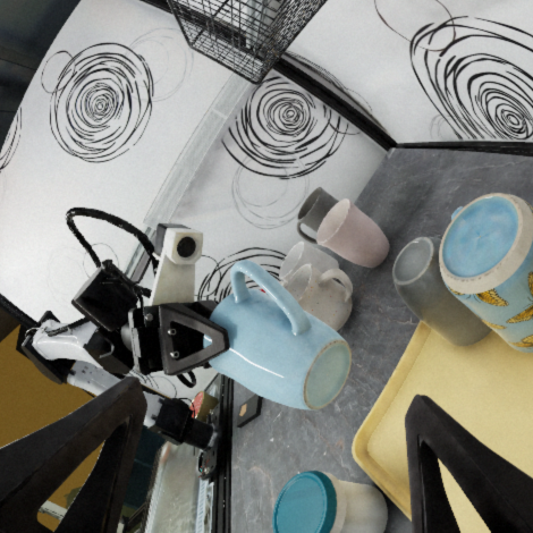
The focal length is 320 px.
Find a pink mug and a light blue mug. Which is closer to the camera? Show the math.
Pink mug: at (350, 230), depth ≈ 46.1 cm
Light blue mug: at (303, 349), depth ≈ 20.9 cm
Compare the depths: 20.9 < 46.1
Closer to the camera: light blue mug
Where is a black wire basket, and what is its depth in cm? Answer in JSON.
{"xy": [180, 26], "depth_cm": 23.1}
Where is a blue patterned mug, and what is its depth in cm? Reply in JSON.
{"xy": [521, 267], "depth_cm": 14.8}
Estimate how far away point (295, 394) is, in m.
0.205
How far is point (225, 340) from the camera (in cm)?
24.1
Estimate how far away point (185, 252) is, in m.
0.302
